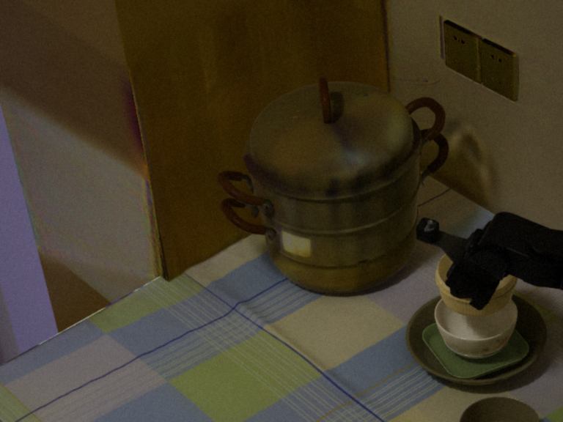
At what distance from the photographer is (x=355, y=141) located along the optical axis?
245.6cm

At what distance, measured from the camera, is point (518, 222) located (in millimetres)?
2192

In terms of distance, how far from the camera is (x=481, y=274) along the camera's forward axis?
7.354ft

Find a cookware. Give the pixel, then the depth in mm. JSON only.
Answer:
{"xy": [341, 124], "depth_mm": 2485}

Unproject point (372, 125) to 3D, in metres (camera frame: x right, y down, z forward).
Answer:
(0.138, -0.130, 2.481)

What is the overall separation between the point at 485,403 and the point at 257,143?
0.53 m

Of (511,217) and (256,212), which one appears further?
(256,212)

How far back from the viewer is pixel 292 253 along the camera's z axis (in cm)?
255.6

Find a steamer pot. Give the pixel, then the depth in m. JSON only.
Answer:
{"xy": [351, 267], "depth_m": 2.543}

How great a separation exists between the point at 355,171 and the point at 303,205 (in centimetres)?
9.7

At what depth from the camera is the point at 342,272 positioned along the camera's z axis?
2547mm

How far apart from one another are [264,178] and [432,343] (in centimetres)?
36.0

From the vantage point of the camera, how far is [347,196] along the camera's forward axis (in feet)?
8.01

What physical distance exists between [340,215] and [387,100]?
0.21 meters

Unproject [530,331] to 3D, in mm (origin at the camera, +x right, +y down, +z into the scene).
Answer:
(377, 183, 2470)

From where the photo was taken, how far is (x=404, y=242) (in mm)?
2577

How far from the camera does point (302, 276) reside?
101.42 inches
